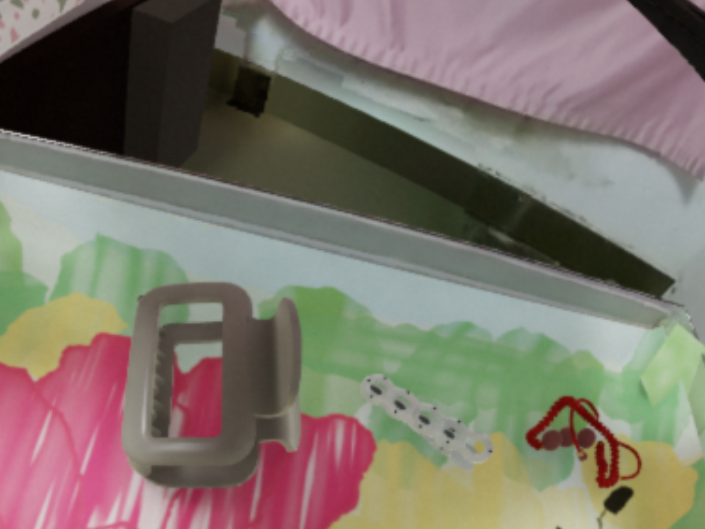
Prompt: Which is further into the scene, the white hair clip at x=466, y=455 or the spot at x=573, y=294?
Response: That's the spot at x=573, y=294.

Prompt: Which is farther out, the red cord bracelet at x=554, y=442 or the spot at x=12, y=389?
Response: The red cord bracelet at x=554, y=442, I'd say.

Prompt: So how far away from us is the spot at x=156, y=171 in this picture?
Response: I'd estimate 20 cm.

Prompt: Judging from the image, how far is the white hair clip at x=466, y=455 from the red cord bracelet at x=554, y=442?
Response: Close to 5 cm.

